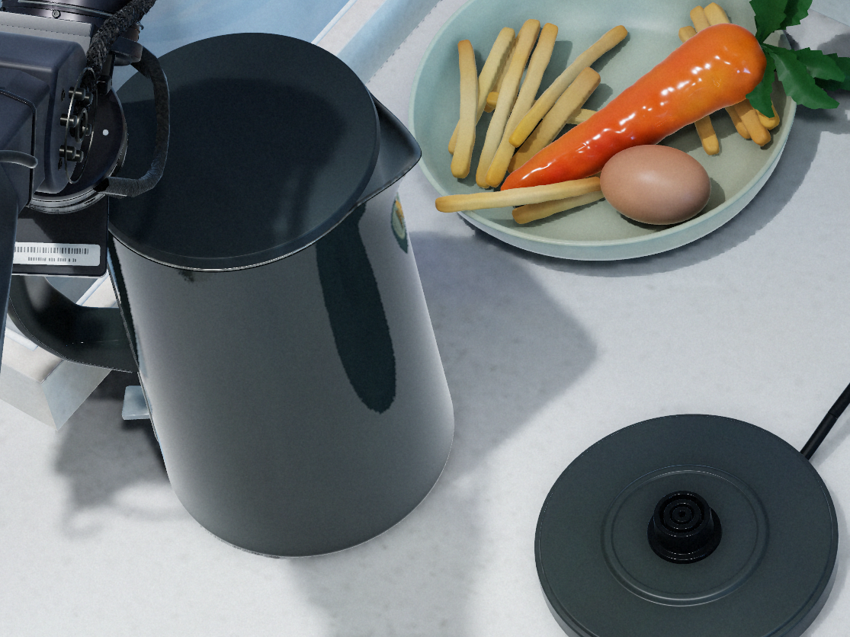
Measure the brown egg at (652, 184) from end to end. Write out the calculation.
True size ≈ 5.4 cm
Edges: (599, 184), (711, 184)
Size in the image = 711 - 599 = 112 px
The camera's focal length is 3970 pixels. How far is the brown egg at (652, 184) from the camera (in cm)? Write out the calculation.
Depth = focal length · true size / size in the image = 3970 · 5.4 / 112 = 191.4 cm
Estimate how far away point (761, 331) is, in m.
1.913
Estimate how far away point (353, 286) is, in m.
1.742
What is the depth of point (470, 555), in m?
1.855
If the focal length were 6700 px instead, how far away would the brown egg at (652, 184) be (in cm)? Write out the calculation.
Depth = focal length · true size / size in the image = 6700 · 5.4 / 112 = 323.0 cm
